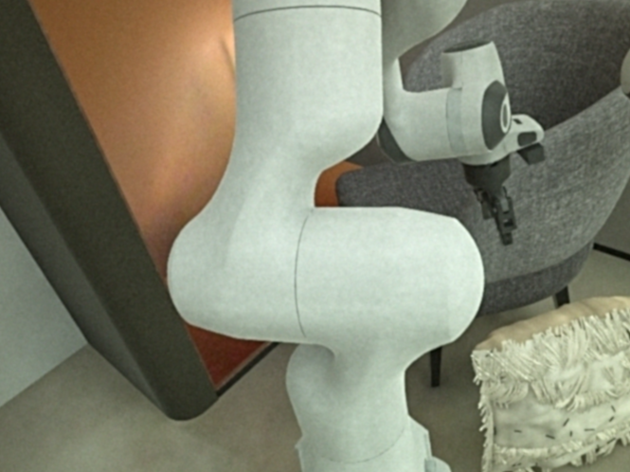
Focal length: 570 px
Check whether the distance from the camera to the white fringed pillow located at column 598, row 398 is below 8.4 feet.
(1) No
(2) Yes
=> 2
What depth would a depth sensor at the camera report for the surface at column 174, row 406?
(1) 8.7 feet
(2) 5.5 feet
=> 2
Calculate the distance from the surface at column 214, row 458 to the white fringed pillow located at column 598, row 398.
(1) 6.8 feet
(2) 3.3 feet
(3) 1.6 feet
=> 2
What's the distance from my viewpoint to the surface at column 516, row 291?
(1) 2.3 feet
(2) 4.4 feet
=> 2
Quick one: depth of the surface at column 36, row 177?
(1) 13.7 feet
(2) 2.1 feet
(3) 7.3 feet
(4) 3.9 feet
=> 4
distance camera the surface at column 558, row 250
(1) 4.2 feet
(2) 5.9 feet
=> 1
